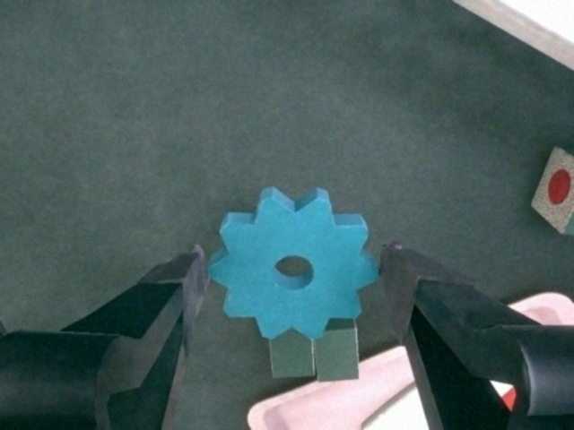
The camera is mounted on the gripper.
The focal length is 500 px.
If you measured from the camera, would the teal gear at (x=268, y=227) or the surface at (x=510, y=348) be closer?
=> the surface at (x=510, y=348)
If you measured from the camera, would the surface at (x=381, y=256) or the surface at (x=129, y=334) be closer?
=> the surface at (x=129, y=334)
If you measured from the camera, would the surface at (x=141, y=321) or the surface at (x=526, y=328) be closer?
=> the surface at (x=526, y=328)
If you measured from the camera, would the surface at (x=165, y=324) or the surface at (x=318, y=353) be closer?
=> the surface at (x=165, y=324)
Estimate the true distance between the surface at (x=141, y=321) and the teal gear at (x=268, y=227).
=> 5.3 cm
